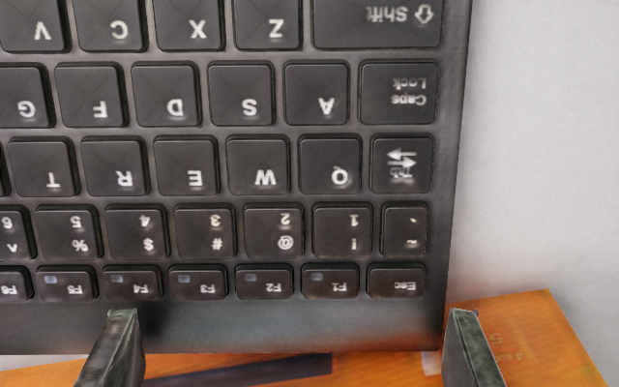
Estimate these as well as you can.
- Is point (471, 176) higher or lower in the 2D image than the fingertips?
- Higher
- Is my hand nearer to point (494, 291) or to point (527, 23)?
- Point (494, 291)
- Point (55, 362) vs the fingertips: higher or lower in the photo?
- Lower
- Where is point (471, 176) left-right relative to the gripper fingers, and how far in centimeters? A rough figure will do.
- Right by 5 centimetres
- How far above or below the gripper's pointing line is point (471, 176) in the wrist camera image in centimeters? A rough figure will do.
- Up by 4 centimetres
